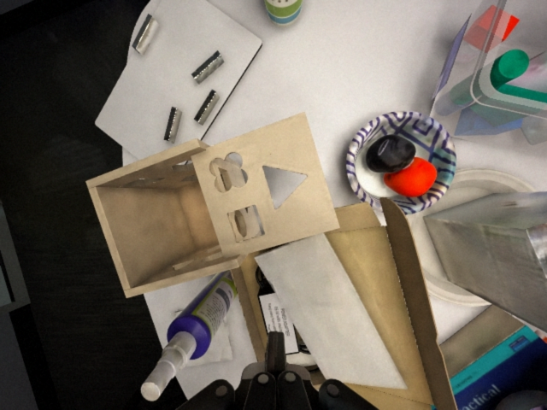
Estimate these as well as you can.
> From the wrist camera's point of view, how high or low is the wooden shape sorter box at (x=191, y=216) relative to the gripper's aim (inches)? Roughly is fine. Return JSON. Use signs: + is down.
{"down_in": -4}
> Measure the gap from the fingertips to the red toy fruit at (x=413, y=173). (Unit: inches) Roughly is fine. Return JSON.
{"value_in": 10}
> In the eye-in-hand camera, how far vertically is the open brown cardboard box at (x=361, y=223) from the gripper's approach line (inches)? Roughly is fine. Return JSON. Use signs: + is down.
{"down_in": -4}
> Looking at the image, how far left or right of the fingertips is the point at (x=484, y=389) (inches)? Roughly is fine. Return JSON. Count left as positive.
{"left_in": -12}
> Tell me the horizontal and vertical moves to align the end effector with the point at (x=352, y=94). (Unit: inches) Roughly is fine. Return JSON. Use signs: + is left and down.
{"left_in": -5, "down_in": -12}
> How should I move — left/right, up/down — so the gripper aims at the point at (x=328, y=114) (inches)? Roughly is fine. Return JSON. Positive means left and down.
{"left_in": -4, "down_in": -11}
> In gripper-forward terms, how far away is the wooden shape sorter box at (x=191, y=216) from the tips (inches)? Roughly is fine. Return JSON.
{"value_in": 7}
